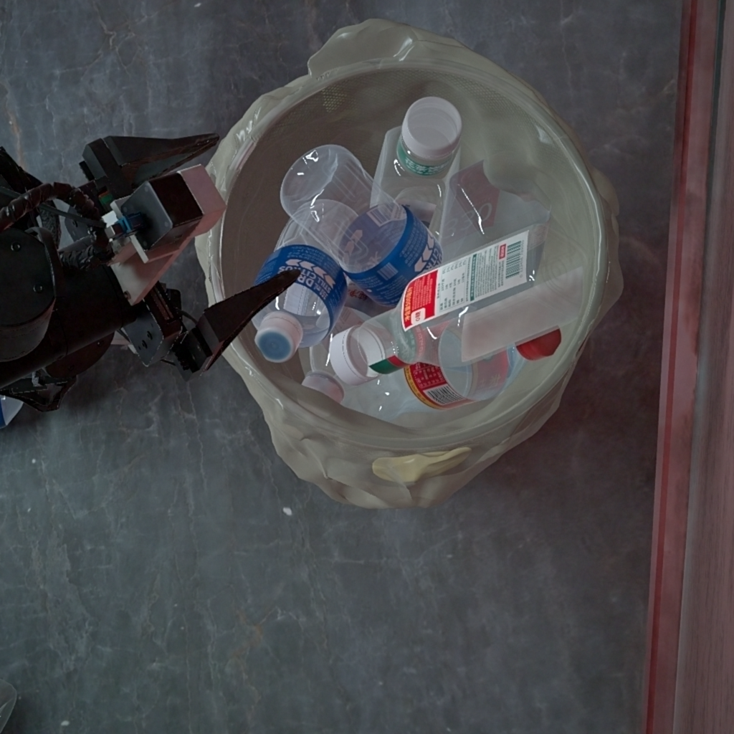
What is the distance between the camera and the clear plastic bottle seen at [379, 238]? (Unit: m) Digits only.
1.62
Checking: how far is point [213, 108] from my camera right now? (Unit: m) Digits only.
1.85
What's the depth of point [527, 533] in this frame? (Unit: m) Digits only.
1.79
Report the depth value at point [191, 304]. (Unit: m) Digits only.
1.82
